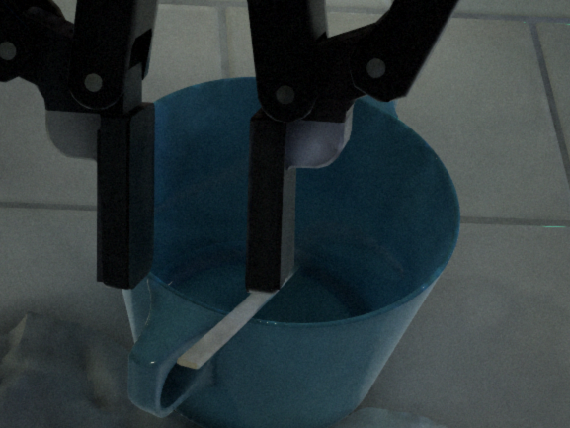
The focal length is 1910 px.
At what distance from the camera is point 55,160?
605mm

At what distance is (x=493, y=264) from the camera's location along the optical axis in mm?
595

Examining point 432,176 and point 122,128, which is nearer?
point 122,128

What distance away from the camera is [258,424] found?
1.711 feet

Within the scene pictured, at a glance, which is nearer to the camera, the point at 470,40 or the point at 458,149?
the point at 458,149

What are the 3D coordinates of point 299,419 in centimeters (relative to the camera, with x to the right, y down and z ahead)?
(0.4, 5.6, 52.2)

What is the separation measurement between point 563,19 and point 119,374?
24.2cm

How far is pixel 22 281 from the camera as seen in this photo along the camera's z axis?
22.29 inches

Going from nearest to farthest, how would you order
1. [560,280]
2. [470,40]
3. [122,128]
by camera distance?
[122,128] → [560,280] → [470,40]

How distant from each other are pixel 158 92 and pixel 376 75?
0.259 metres

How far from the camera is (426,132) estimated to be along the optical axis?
25.01 inches

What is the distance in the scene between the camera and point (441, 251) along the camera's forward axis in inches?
20.29

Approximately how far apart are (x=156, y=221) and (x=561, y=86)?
0.179 meters

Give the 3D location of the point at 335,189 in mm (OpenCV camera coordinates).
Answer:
(15, -7, 559)

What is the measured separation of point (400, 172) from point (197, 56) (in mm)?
132

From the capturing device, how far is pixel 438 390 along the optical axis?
1.819 feet

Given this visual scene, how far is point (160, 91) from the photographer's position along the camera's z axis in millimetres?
635
